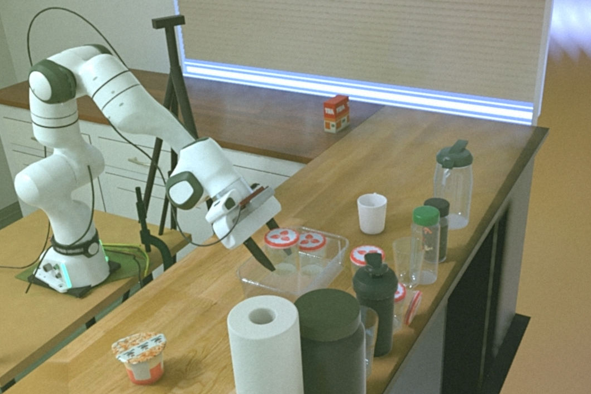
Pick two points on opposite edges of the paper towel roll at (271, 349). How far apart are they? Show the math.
Physical size ≈ 11.1 cm
Edges: (231, 352), (300, 347)
Apparent size = √((300 − 231)² + (352 − 347)²) = 69 px
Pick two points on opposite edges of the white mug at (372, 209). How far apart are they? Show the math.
Physical size ≈ 11.5 cm
Edges: (372, 194), (372, 234)
Apparent size = 234 − 194 = 40 px
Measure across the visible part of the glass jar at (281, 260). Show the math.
Physical size ≈ 6.5 cm
Edges: (270, 261), (298, 259)
Apparent size = √((298 − 270)² + (261 − 259)²) = 28 px
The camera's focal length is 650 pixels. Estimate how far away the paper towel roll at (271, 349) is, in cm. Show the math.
Depth = focal length × physical size ÷ apparent size = 650 × 11.1 ÷ 69 = 104.6 cm
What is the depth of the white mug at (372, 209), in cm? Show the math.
Depth = focal length × physical size ÷ apparent size = 650 × 11.5 ÷ 40 = 186.9 cm
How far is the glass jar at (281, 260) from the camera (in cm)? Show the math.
Depth = focal length × physical size ÷ apparent size = 650 × 6.5 ÷ 28 = 150.9 cm
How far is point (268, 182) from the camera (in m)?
2.466
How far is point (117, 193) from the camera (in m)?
2.921
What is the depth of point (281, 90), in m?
2.989
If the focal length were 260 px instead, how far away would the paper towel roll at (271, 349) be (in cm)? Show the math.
Depth = focal length × physical size ÷ apparent size = 260 × 11.1 ÷ 69 = 41.8 cm
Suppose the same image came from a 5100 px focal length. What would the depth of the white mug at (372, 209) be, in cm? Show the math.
Depth = focal length × physical size ÷ apparent size = 5100 × 11.5 ÷ 40 = 1466.2 cm
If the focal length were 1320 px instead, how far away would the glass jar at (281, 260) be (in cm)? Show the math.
Depth = focal length × physical size ÷ apparent size = 1320 × 6.5 ÷ 28 = 306.4 cm
